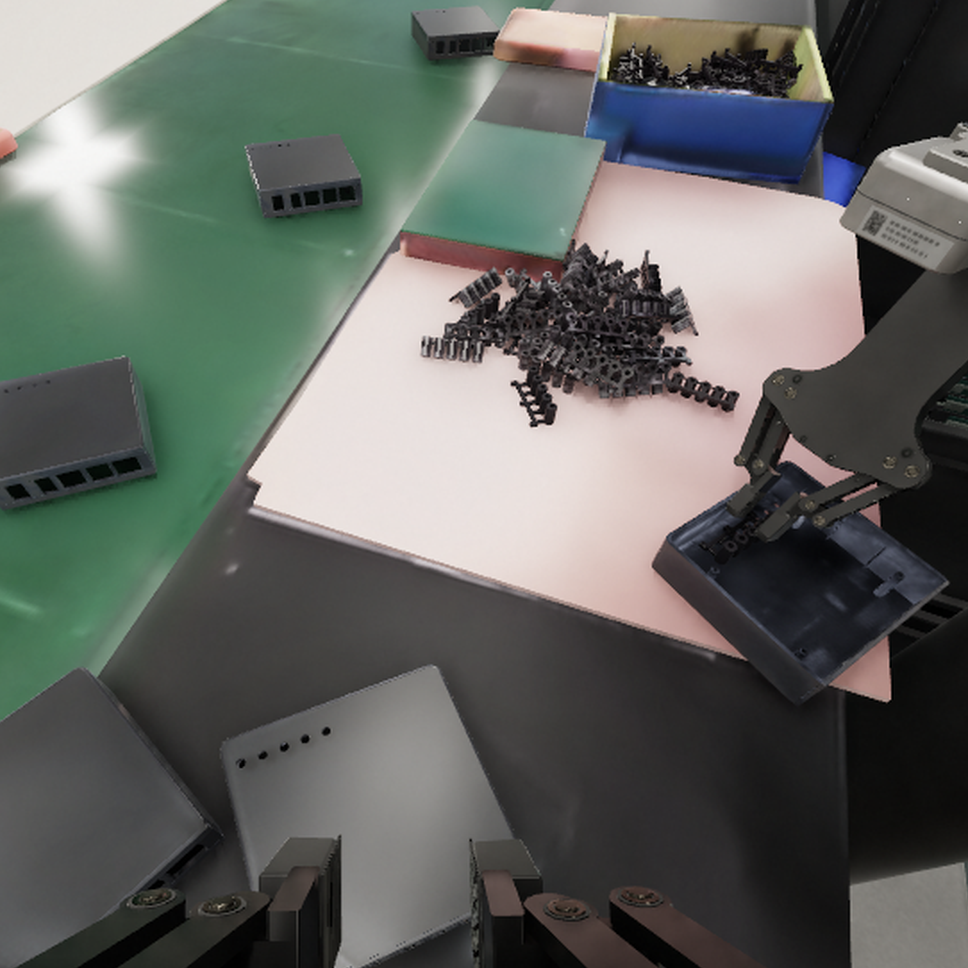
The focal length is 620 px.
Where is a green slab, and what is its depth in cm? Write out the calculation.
Pixel: (479, 220)
Opposite edges: (428, 184), (583, 213)
Apparent size = √((583 - 428)² + (213 - 184)²) = 158 px
Real size ≈ 14.6 cm
Depth = focal length · real size / apparent size = 620 · 14.6 / 158 = 57.3 cm
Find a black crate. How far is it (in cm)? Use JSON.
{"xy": [961, 518], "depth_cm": 75.7}
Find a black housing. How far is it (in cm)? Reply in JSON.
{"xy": [788, 618], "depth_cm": 35.6}
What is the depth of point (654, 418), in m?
0.447
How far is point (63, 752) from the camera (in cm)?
28.5
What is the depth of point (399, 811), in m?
0.273
